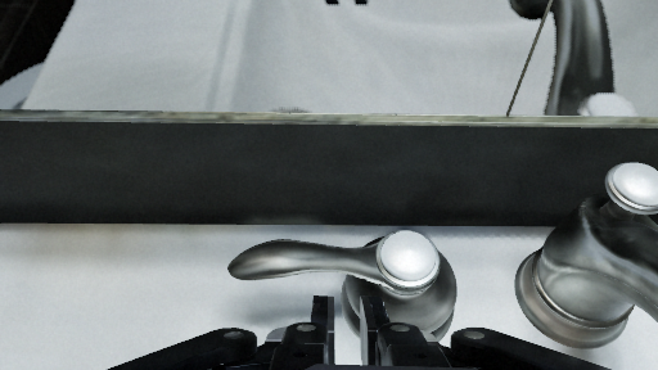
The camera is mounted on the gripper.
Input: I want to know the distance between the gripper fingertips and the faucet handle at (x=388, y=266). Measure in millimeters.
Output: Roughly 73 millimeters
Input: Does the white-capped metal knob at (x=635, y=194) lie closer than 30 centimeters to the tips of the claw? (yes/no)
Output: Yes
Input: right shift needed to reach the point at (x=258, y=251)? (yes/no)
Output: No
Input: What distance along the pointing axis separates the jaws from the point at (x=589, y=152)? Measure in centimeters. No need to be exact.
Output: Roughly 10 centimeters
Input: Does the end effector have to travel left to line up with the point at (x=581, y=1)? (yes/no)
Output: No
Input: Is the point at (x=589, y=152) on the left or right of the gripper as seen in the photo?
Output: Right
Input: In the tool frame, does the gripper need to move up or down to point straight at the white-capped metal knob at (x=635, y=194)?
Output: Up
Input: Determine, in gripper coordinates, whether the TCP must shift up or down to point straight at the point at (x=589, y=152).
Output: Up
